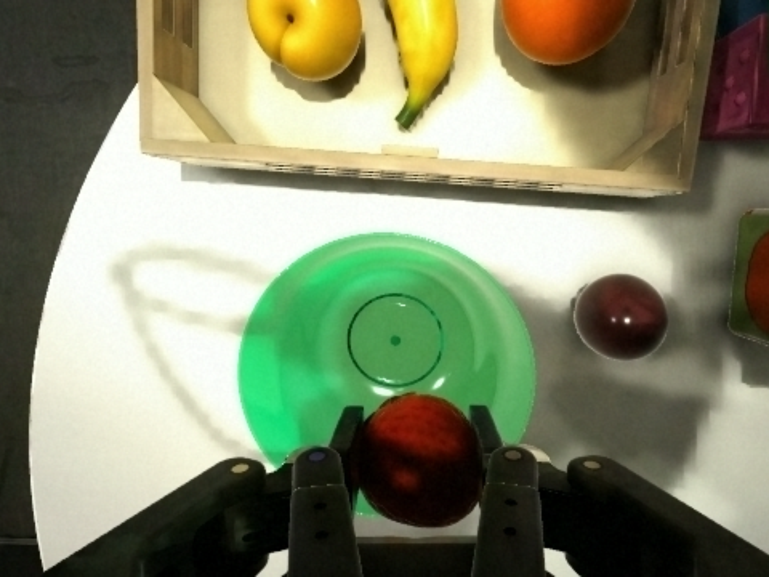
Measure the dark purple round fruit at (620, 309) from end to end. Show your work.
Physical size ≈ 5.1 cm
Edge pixels: (620, 274), (620, 360)
Size in pixels = 360 − 274 = 86 px
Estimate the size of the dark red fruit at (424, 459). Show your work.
Physical size ≈ 3.7 cm
Edge pixels: (359, 459), (475, 459)
Size in pixels = 475 − 359 = 116 px
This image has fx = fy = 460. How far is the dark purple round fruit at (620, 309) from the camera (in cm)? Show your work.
Depth = focal length × physical size / size in pixels = 460 × 5.1 / 86 = 27.3 cm
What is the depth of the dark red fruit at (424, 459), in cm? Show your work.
Depth = focal length × physical size / size in pixels = 460 × 3.7 / 116 = 14.7 cm
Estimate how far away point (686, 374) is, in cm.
31.3
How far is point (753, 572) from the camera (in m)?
0.077
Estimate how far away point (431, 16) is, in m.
0.246
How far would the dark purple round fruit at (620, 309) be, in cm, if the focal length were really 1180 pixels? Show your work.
Depth = focal length × physical size / size in pixels = 1180 × 5.1 / 86 = 70.0 cm
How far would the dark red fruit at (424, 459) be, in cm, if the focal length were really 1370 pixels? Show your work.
Depth = focal length × physical size / size in pixels = 1370 × 3.7 / 116 = 43.7 cm
